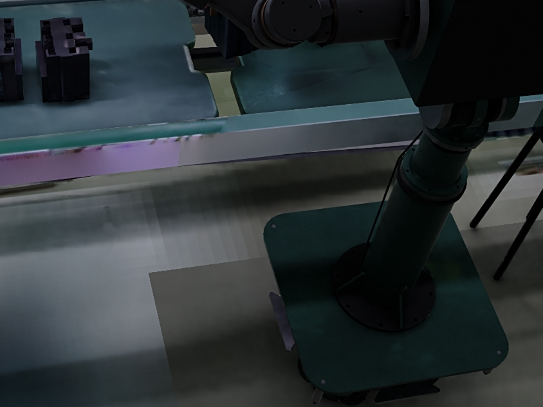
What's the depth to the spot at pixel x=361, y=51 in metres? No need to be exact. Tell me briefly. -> 2.2 m.
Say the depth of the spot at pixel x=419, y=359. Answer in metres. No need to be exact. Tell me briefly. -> Roughly 2.3 m from the viewpoint.
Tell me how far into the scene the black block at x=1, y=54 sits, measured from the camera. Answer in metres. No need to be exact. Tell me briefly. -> About 1.9 m.
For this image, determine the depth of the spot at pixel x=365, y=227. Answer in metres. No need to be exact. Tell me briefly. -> Roughly 2.5 m from the viewpoint.
